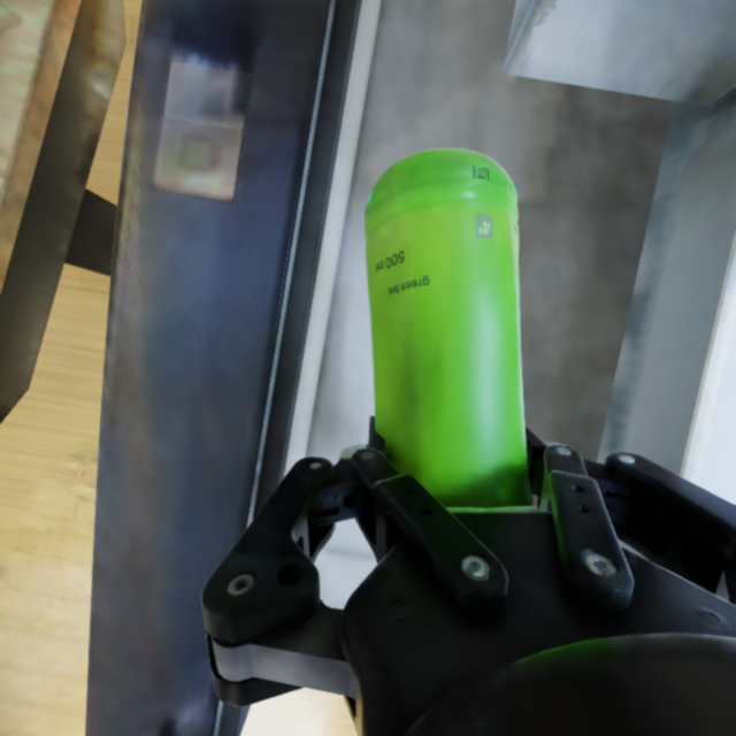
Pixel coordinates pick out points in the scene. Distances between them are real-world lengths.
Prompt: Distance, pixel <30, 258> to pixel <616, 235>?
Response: approx. 643 mm

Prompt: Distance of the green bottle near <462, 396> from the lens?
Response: approx. 113 mm

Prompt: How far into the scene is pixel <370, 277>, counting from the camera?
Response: approx. 140 mm

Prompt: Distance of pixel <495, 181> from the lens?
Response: approx. 116 mm

